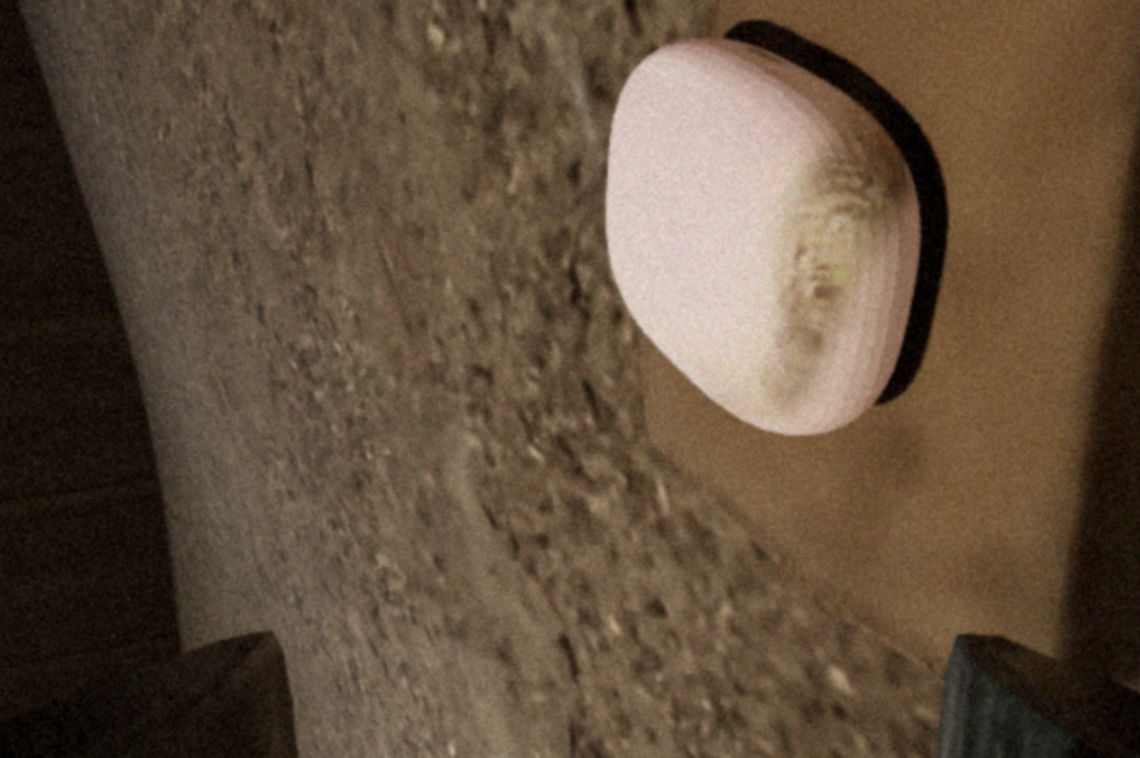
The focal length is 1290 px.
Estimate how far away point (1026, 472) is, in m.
0.167
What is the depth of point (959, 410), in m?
0.175
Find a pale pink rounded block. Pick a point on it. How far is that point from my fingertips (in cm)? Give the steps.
Where the fingertips would meet: pixel (604, 740), depth ≈ 7.4 cm
Pale pink rounded block: pixel (815, 260), depth ≈ 16.0 cm
Forward = object depth - fingertip depth = 16.0 - 7.4 = 8.6 cm
Right of the fingertips ≈ 2.6 cm
Down from the fingertips ≈ -4.4 cm
Total distance = sqrt(forward^2 + right^2 + down^2) = sqrt(8.6^2 + 2.6^2 + (-4.4)^2) = 10.0 cm
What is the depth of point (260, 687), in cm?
6.7
